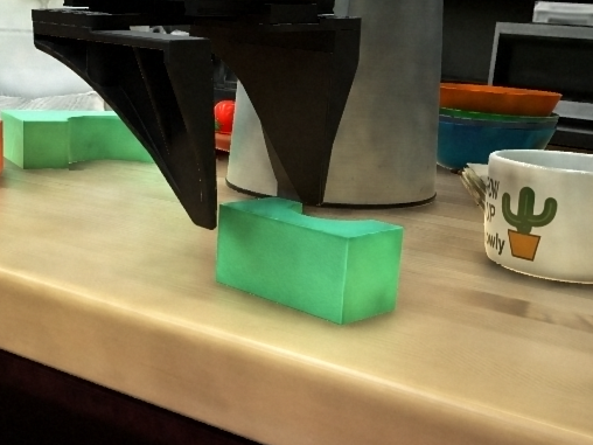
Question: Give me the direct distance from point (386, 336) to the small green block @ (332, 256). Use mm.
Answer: 38 millimetres

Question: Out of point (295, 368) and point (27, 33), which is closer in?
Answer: Point (295, 368)

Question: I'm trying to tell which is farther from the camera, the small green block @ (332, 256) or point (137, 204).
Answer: Point (137, 204)

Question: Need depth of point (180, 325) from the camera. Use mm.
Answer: 347 millimetres

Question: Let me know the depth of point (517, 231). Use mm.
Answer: 450 millimetres

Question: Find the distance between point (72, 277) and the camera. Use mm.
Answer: 394 millimetres

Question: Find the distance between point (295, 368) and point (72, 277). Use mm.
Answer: 127 millimetres

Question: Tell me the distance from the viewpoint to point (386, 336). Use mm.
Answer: 347 millimetres

